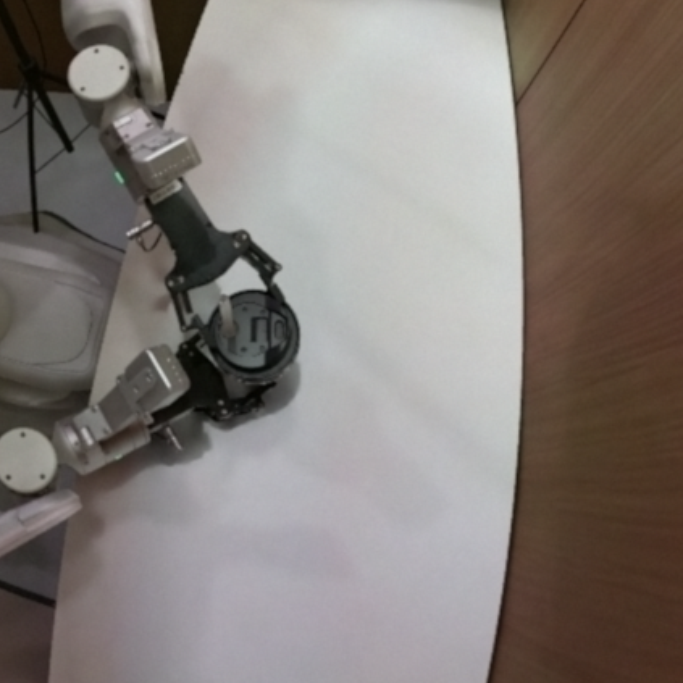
Depth reading at point (480,438)?
Options: 2.5 inches | 24.5 inches | 5.3 inches | 11.4 inches
24.5 inches
Figure out whether point (52,238) or point (365,464) is nearer the camera.
Options: point (365,464) | point (52,238)
point (365,464)
depth of point (55,238)
Options: 138.4 inches | 25.7 inches | 45.1 inches | 79.0 inches
45.1 inches
What is the depth value of point (517,391)?
Options: 12.2 inches | 25.3 inches | 52.1 inches
25.3 inches
Looking at this photo, what's the depth of point (486,557)?
Options: 23.3 inches | 3.5 inches | 12.4 inches | 6.6 inches
23.3 inches
From where this photo was taken, how far away is point (222,439)?
Options: 13.0 inches | 22.8 inches
22.8 inches
